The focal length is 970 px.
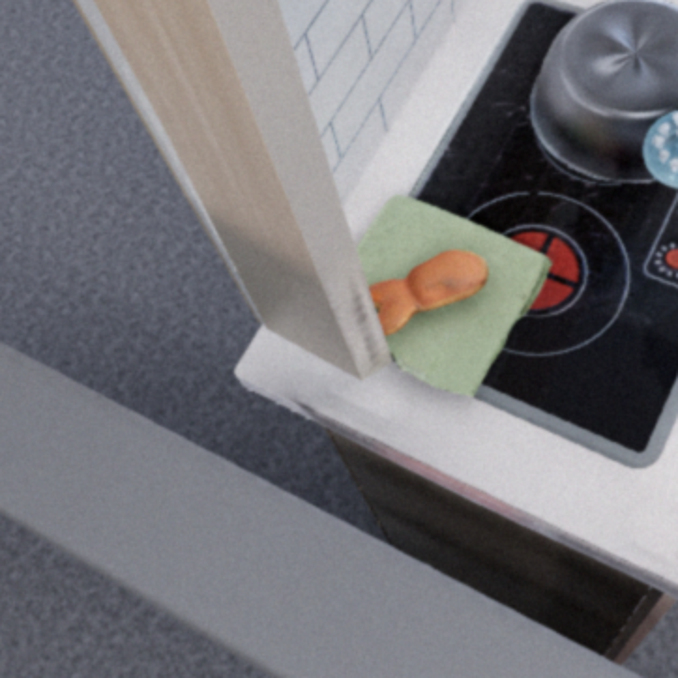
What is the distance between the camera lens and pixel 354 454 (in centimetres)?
80.2

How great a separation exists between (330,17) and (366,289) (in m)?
0.146

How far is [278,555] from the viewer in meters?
0.270

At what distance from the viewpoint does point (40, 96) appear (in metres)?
1.538

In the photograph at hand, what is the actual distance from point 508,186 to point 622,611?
1.331 ft

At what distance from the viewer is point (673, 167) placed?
0.473 metres

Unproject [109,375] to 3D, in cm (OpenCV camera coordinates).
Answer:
(-30.6, 4.7, 131.7)

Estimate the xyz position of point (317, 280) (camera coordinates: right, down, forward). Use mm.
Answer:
(-10, -27, 445)

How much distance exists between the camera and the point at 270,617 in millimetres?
264

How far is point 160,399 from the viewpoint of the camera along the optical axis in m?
1.290

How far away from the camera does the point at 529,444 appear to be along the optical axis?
529mm

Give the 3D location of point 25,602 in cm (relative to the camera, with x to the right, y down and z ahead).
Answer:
(-37.9, 31.7, 121.2)

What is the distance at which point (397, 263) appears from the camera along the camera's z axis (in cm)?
57.4

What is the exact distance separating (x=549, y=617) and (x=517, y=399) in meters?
0.570

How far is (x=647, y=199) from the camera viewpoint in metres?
0.571
